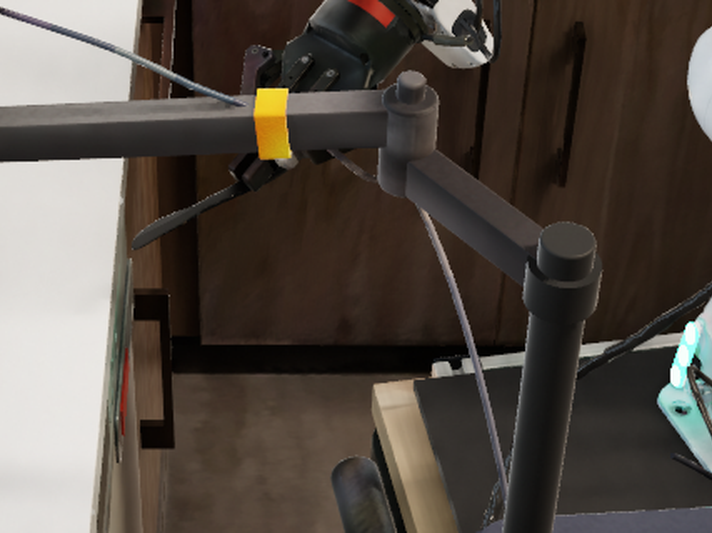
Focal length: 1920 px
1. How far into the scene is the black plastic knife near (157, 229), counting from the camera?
4.6 ft
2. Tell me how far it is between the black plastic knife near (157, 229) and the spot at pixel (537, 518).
1.3 ft
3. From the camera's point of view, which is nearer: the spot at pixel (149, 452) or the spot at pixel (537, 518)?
the spot at pixel (537, 518)
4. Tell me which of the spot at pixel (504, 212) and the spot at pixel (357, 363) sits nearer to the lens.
the spot at pixel (504, 212)
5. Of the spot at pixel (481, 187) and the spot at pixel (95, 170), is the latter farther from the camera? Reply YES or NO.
YES
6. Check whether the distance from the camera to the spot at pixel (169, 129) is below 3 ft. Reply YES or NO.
NO
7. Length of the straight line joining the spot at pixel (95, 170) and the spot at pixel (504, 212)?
2.0 ft
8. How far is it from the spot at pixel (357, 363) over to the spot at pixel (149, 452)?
1.8 ft
